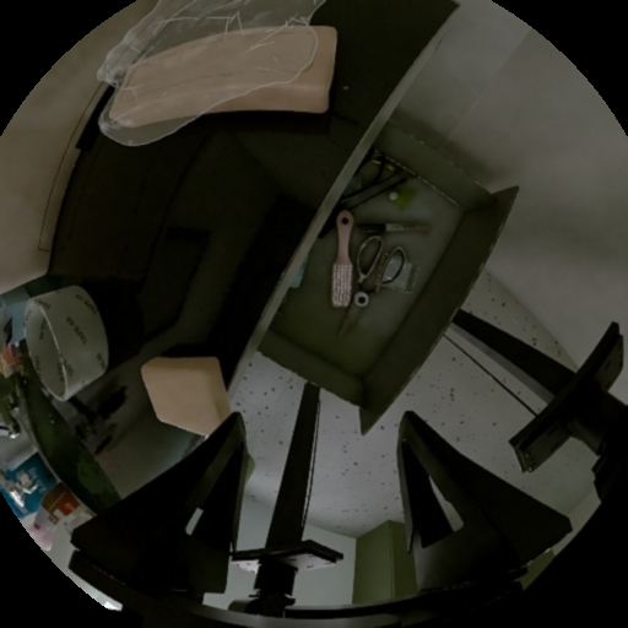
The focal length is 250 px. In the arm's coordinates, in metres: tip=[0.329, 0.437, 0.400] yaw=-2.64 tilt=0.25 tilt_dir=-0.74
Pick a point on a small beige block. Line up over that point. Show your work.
Small beige block: at (168, 386)
Where the gripper would land: (331, 296)
Gap right in the image ≈ -0.085 m
Gap up in the image ≈ 0.002 m
Image right, in the arm's axes = (cos(yaw), sin(yaw)) = (cos(-2.64), sin(-2.64)) = (-0.877, -0.481)
Image up, in the arm's axes = (-sin(yaw), cos(yaw)) = (0.481, -0.877)
Move = gap right × image right + gap up × image up = -0.085 × (-0.877, -0.481) + 0.002 × (0.481, -0.877) = (0.076, 0.039) m
Goal = tip + move = (0.329, 0.437) + (0.076, 0.039) = (0.405, 0.476) m
Distance to move = √(0.076² + 0.039²) = 0.085 m
Lined up before the move (within 0.02 m)? 0.085 ≥ 0.02, so no
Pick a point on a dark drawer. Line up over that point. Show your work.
Dark drawer: at (451, 243)
Where the gripper would land: (331, 296)
Gap right in the image ≈ 0.206 m
Gap up in the image ≈ 0.100 m
Image right, in the arm's axes = (cos(yaw), sin(yaw)) = (cos(-2.64), sin(-2.64)) = (-0.877, -0.481)
Image up, in the arm's axes = (-sin(yaw), cos(yaw)) = (0.481, -0.877)
Move = gap right × image right + gap up × image up = 0.206 × (-0.877, -0.481) + 0.100 × (0.481, -0.877) = (-0.133, -0.187) m
Goal = tip + move = (0.329, 0.437) + (-0.133, -0.187) = (0.196, 0.250) m
Distance to move = √((-0.133)² + (-0.187)²) = 0.229 m
Lined up before the move (within 0.02 m)? 0.229 ≥ 0.02, so no
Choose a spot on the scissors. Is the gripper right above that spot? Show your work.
Scissors: at (356, 307)
Where the gripper would land: (331, 296)
Gap right in the image ≈ 0.041 m
Gap up in the image ≈ -0.016 m
Image right, in the arm's axes = (cos(yaw), sin(yaw)) = (cos(-2.64), sin(-2.64)) = (-0.877, -0.481)
Image up, in the arm's axes = (-sin(yaw), cos(yaw)) = (0.481, -0.877)
Move = gap right × image right + gap up × image up = 0.041 × (-0.877, -0.481) + (-0.016) × (0.481, -0.877) = (-0.044, -0.006) m
Goal = tip + move = (0.329, 0.437) + (-0.044, -0.006) = (0.285, 0.431) m
Distance to move = √((-0.044)² + (-0.006)²) = 0.044 m
Lined up (within 0.02 m)? 0.044 ≥ 0.02, so no
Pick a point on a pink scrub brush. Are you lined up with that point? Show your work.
Pink scrub brush: at (344, 269)
Where the gripper would land: (331, 296)
Gap right in the image ≈ 0.020 m
Gap up in the image ≈ 0.046 m
Image right, in the arm's axes = (cos(yaw), sin(yaw)) = (cos(-2.64), sin(-2.64)) = (-0.877, -0.481)
Image up, in the arm's axes = (-sin(yaw), cos(yaw)) = (0.481, -0.877)
Move = gap right × image right + gap up × image up = 0.020 × (-0.877, -0.481) + 0.046 × (0.481, -0.877) = (0.005, -0.050) m
Goal = tip + move = (0.329, 0.437) + (0.005, -0.050) = (0.334, 0.387) m
Distance to move = √(0.005² + (-0.050)²) = 0.050 m
Lined up (within 0.02 m)? 0.050 ≥ 0.02, so no
